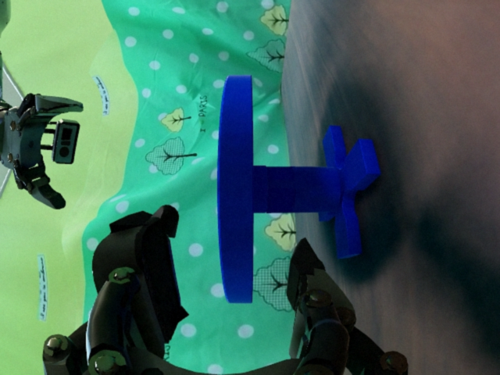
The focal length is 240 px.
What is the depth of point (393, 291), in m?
0.130
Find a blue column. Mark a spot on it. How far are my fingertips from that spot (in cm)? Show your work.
Where the fingertips would meet: pixel (236, 252), depth ≈ 12.3 cm
Blue column: pixel (312, 186), depth ≈ 20.1 cm
Forward = object depth − fingertip depth = 20.1 − 12.3 = 7.8 cm
Right of the fingertips ≈ 6.0 cm
Down from the fingertips ≈ -3.5 cm
Distance = √(forward² + right² + down²) = √(7.8² + 6.0² + (-3.5)²) = 10.4 cm
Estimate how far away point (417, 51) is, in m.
0.098
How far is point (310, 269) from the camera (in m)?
0.093
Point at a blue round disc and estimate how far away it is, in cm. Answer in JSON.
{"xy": [248, 187], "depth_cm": 12.1}
